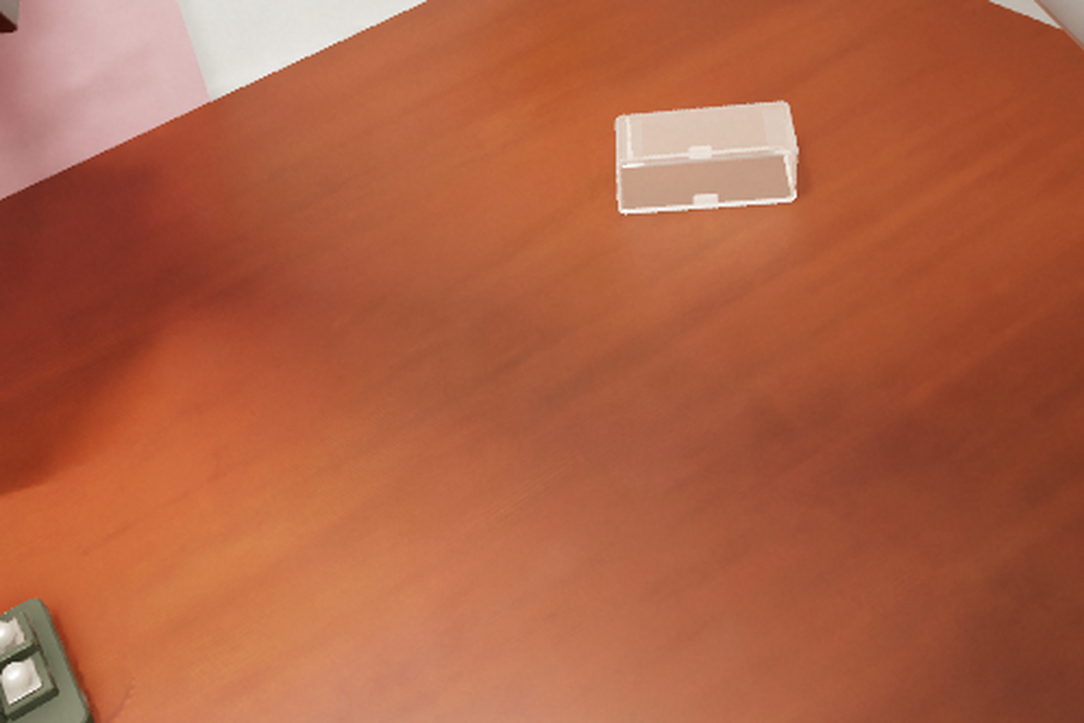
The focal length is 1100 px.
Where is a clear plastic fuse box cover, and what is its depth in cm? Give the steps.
Location: (688, 168)
Opposite edges: (616, 164), (798, 150)
Size in pixels = √((798 − 616)² + (164 − 150)²) = 183 px
Physical size ≈ 6.2 cm
Distance = focal length × physical size ÷ size in pixels = 1100 × 6.2 ÷ 183 = 37.3 cm
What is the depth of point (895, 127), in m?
0.410
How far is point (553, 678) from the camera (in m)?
0.285
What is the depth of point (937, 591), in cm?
28.3
